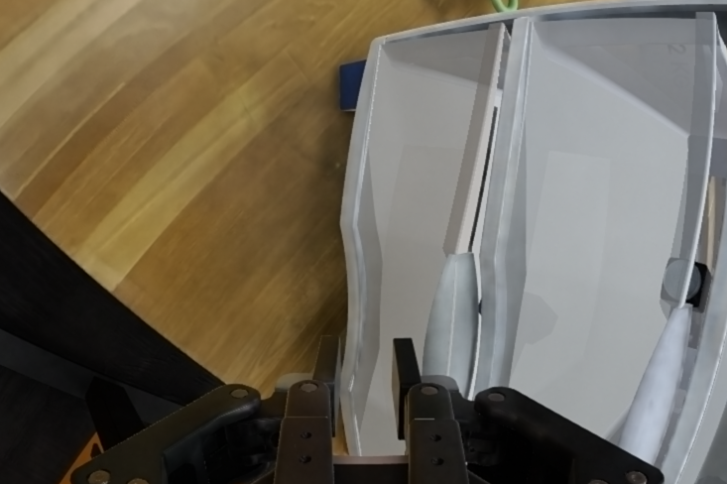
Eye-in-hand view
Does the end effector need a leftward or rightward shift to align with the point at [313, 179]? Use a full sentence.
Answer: In the photo, the point at [313, 179] is found to the left of the gripper.
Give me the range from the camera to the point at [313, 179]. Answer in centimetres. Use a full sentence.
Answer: The point at [313, 179] lies at roughly 27.0 cm from the camera.
